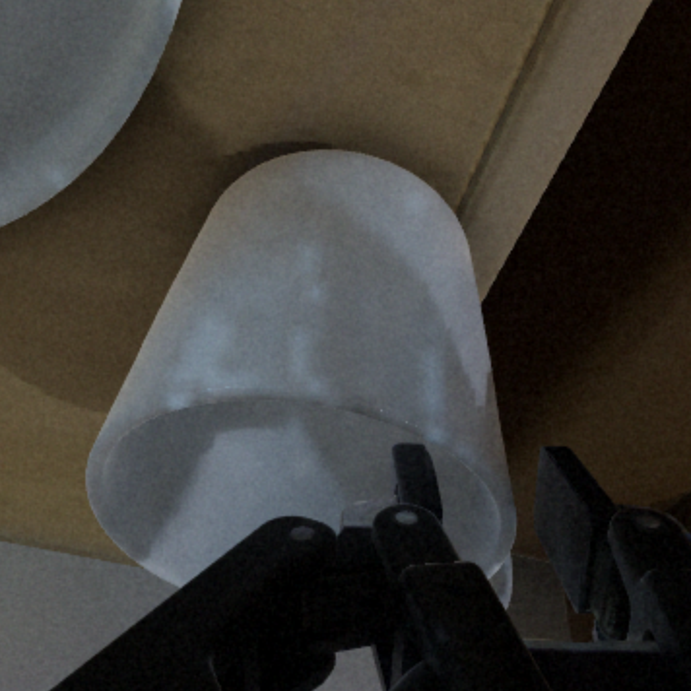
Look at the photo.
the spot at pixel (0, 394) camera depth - 28.7 cm.
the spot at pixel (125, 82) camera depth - 16.7 cm.
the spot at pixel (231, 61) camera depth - 18.2 cm.
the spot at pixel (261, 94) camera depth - 18.7 cm.
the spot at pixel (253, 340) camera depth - 12.6 cm.
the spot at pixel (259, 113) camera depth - 19.1 cm.
